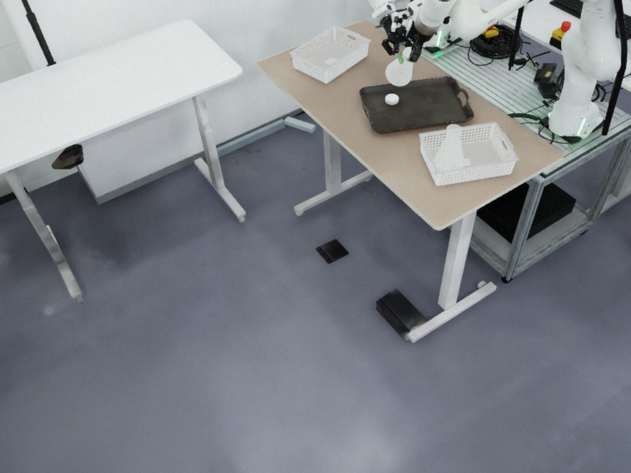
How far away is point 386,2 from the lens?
2222 mm

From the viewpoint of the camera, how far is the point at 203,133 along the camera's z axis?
2984mm

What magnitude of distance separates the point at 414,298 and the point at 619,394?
94.1 cm

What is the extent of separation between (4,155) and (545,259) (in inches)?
96.43

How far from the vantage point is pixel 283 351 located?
105.55 inches

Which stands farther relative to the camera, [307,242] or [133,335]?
[307,242]

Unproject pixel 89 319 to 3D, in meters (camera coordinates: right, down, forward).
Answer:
(-1.078, 0.393, 2.845)

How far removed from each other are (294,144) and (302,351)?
1.420m

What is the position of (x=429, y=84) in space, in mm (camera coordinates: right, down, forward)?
(461, -614, 2421)

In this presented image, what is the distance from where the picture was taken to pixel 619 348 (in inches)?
102.74

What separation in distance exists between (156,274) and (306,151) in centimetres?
116.8

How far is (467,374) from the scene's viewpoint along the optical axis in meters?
2.564

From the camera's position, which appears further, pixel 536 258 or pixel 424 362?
pixel 536 258

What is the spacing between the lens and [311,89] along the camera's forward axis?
8.038ft

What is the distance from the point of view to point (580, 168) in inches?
132.20

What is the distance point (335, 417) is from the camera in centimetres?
246.4

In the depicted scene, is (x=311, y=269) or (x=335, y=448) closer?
(x=335, y=448)
